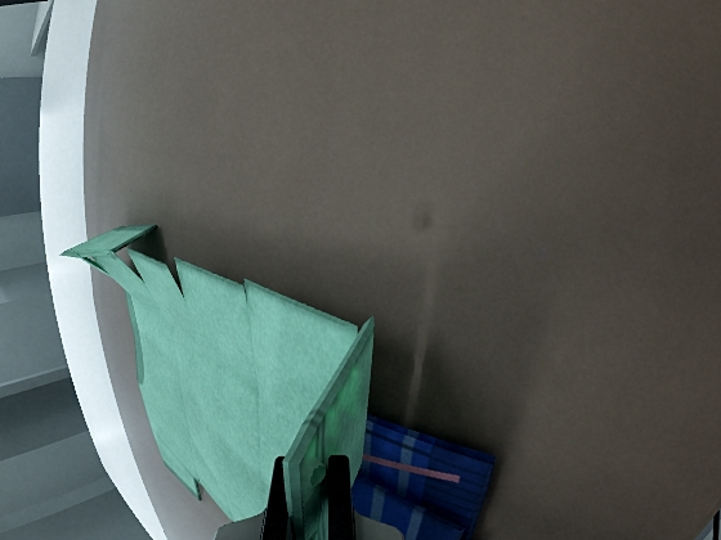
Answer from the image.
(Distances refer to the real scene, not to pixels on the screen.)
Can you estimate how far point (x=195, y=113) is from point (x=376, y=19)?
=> 16.6 cm.
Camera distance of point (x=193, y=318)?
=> 24.5 cm.
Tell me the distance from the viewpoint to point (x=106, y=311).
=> 49.2 cm.
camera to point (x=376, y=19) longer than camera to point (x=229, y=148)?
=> No.
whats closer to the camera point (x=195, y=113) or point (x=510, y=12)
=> Point (x=510, y=12).
